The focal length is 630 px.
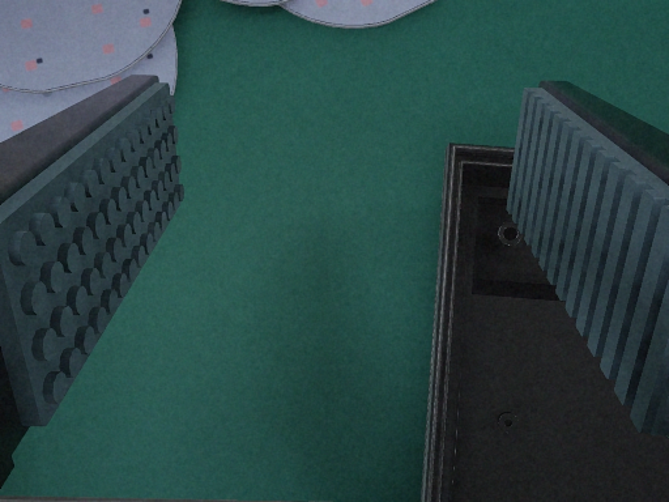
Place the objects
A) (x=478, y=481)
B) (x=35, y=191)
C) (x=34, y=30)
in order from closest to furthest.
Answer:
(x=35, y=191) < (x=478, y=481) < (x=34, y=30)

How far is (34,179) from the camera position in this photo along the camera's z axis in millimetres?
63

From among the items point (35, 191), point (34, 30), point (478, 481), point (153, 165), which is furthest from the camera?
point (34, 30)

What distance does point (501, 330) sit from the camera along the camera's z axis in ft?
0.623

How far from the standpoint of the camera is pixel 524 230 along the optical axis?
4.12 inches

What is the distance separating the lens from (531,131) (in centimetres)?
10.1

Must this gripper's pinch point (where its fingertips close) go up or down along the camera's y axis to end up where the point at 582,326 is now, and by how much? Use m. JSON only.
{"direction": "down", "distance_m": 0.029}

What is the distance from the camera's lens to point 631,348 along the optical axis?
65mm

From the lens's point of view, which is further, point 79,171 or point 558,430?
point 558,430

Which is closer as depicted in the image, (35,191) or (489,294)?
(35,191)

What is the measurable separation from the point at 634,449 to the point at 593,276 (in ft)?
0.450

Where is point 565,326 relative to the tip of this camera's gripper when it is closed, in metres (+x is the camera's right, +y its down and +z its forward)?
(0.067, 0.042, 0.076)

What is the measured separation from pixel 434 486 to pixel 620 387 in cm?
11.2

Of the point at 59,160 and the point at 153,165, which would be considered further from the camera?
the point at 153,165

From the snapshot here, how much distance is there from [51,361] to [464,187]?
0.148 m

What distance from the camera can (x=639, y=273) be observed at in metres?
0.065

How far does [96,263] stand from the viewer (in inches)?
2.94

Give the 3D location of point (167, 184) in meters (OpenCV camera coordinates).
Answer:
(-0.027, -0.011, 0.102)

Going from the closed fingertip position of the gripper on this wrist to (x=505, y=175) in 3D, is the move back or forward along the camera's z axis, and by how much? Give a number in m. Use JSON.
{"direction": "forward", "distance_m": 0.070}

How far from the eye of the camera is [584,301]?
7.8 cm

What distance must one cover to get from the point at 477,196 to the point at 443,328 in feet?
0.155

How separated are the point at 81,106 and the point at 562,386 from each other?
157 millimetres

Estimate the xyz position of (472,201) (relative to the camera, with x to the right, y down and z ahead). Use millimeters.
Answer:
(42, -15, 192)

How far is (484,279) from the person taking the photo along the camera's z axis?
20.1cm

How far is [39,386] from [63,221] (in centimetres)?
1.6

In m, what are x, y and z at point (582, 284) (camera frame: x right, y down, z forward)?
(0.031, 0.004, 0.080)

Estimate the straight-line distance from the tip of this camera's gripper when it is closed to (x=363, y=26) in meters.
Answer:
0.121
